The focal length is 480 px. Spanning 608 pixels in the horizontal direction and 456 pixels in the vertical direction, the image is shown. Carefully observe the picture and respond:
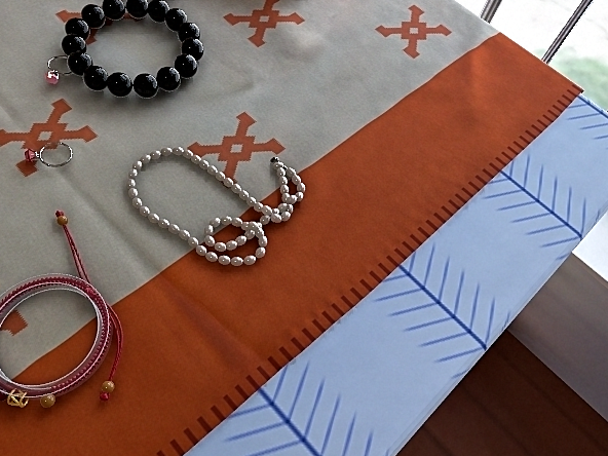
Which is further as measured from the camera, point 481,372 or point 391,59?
point 481,372

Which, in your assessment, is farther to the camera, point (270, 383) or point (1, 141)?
point (1, 141)

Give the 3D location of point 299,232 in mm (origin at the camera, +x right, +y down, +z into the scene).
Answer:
(-3, 3, 281)

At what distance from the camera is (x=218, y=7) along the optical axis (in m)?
0.36

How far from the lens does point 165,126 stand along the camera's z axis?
0.30 meters

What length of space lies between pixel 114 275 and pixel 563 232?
0.882ft

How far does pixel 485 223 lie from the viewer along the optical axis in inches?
11.84

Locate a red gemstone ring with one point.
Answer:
(33, 157)

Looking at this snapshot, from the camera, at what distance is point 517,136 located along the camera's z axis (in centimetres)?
33.6

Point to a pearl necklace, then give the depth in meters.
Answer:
(274,215), 0.277 meters

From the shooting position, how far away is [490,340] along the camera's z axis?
0.27 m

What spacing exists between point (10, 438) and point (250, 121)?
21.6 cm

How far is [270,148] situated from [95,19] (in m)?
0.15

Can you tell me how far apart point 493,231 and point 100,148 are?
0.25 metres

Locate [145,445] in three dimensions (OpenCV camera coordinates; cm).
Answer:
(-7.3, 10.0, 22.0)

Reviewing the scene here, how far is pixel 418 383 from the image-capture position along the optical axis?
0.25 meters

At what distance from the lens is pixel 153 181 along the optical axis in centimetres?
28.6

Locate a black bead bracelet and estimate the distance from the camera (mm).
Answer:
(187,30), 327 mm

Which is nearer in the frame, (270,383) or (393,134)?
(270,383)

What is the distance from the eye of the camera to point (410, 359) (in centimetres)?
25.5

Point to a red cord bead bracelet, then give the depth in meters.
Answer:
[109,387], 0.225 meters
